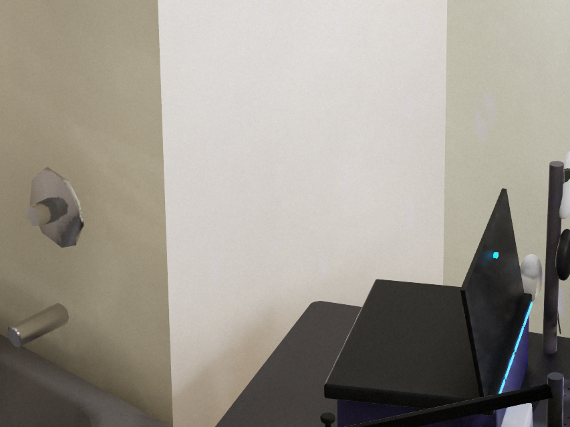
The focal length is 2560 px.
(1) What's the depth of the laptop near (396,324) in this frame? [cm] No need to be exact.
Solution: 450 cm
(2) What's the depth of pixel (139,77) in this frame? [cm] No need to be exact.
Solution: 487 cm
(3) What's the depth of pixel (140,227) in this frame? [cm] No need to be exact.
Solution: 501 cm
(4) What's the depth of pixel (519,373) in this frame? [cm] No need to be exact.
Solution: 456 cm
(5) What's the depth of pixel (296,98) in this frame? [cm] No need to be exact.
Solution: 510 cm
(6) What's the depth of pixel (77,257) in this frame? [cm] No need to be exact.
Solution: 521 cm
